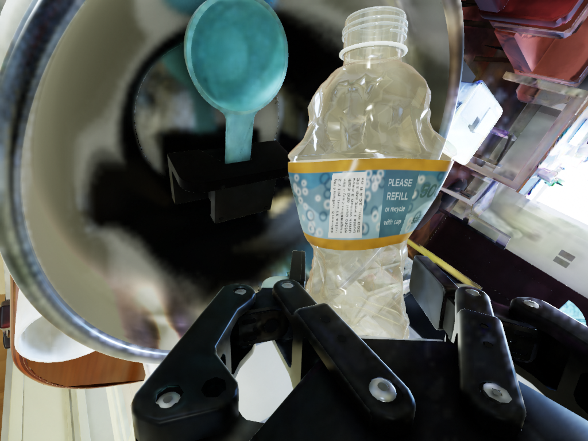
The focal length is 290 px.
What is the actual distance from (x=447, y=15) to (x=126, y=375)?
653mm

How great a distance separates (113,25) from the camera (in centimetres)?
15.2

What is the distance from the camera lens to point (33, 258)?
99 mm

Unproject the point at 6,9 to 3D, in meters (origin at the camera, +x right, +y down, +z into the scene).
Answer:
(-0.110, -0.080, 0.110)

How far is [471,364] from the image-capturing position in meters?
0.073

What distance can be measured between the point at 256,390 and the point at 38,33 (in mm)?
2045

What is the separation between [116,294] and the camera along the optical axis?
0.541ft

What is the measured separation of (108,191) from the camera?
0.199 m

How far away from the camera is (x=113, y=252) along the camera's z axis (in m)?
0.186

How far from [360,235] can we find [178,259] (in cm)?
17.2

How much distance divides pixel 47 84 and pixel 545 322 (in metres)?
0.200

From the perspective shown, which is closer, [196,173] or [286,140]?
[196,173]

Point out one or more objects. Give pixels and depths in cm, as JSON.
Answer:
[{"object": "clear bottle", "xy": [373, 170], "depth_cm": 12.2}, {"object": "light blue measuring cup", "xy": [225, 60], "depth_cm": 21.3}]

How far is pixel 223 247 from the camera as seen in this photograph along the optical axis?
27.6 centimetres

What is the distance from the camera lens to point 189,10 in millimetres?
183

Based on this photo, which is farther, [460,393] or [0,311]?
[0,311]

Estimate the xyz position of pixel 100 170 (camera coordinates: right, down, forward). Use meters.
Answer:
(-0.129, -0.033, 0.192)

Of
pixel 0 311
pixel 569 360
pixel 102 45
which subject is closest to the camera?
pixel 569 360
